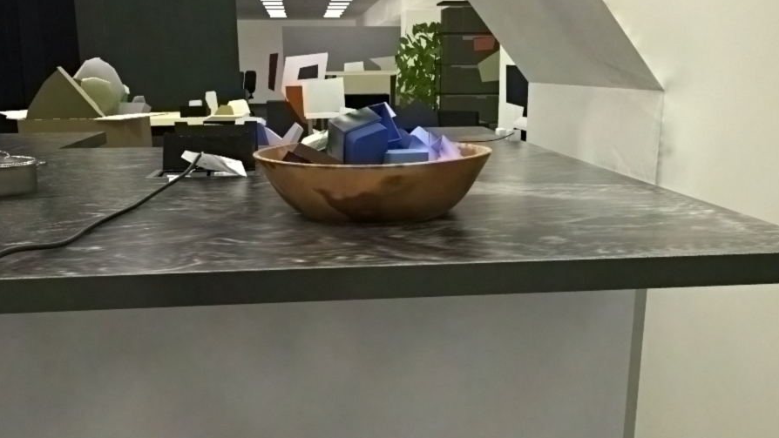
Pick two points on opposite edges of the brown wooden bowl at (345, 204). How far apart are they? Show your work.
Actual span ≈ 28.3 cm
Opposite edges: (271, 183), (473, 182)
Apparent span = √((473 − 271)² + (183 − 182)²) = 202 px
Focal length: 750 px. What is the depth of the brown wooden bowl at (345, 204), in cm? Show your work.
Distance from the camera = focal length × actual span ÷ apparent span = 750 × 28.3 ÷ 202 = 105.1 cm
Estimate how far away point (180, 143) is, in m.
1.61
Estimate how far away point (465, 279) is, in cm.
83.9
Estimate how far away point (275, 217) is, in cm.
108.9
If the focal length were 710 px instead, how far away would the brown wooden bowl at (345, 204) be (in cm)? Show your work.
Distance from the camera = focal length × actual span ÷ apparent span = 710 × 28.3 ÷ 202 = 99.5 cm
